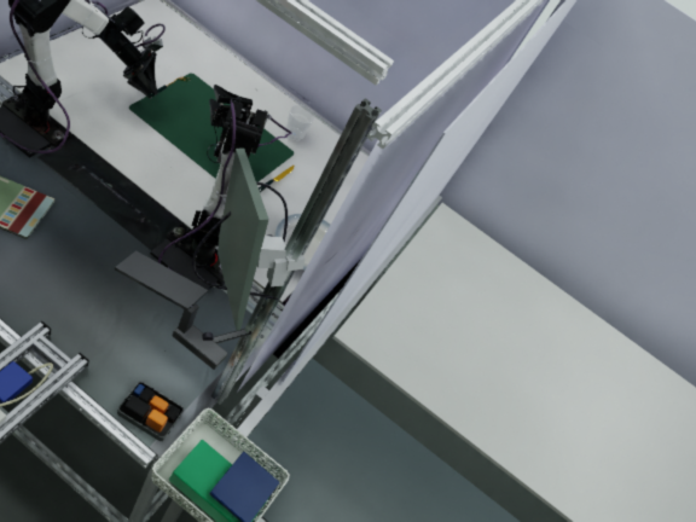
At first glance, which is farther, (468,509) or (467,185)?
(467,185)

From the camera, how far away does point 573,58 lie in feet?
6.294

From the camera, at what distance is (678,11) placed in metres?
1.733

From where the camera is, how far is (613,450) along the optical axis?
6.551 ft

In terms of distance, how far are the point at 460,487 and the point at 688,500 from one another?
0.702 m

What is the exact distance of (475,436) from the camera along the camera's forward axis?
1851 mm

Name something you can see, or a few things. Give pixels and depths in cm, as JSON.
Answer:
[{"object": "clear cup", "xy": [296, 121], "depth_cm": 221.4}, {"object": "colorful booklet", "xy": [9, 215], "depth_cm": 171.9}, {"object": "orange block", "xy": [157, 413], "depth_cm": 153.0}, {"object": "blue block", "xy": [239, 482], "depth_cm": 148.4}, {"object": "black tray", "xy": [129, 407], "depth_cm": 152.3}, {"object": "green block", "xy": [201, 471], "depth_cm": 148.3}]

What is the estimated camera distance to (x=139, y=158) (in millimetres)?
2001

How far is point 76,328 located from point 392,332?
830mm

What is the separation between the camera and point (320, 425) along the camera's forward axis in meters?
1.718

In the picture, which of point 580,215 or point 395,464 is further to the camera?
point 580,215

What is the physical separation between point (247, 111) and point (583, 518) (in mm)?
1336

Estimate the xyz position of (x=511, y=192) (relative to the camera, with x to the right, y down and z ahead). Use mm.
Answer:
(517, -216, 2250)

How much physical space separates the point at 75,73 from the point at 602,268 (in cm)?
174.3

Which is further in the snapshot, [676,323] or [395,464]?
[676,323]

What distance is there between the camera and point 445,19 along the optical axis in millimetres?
2020

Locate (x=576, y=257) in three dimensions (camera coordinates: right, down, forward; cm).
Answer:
(72.5, -1.0, 226.8)

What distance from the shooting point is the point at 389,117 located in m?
0.982
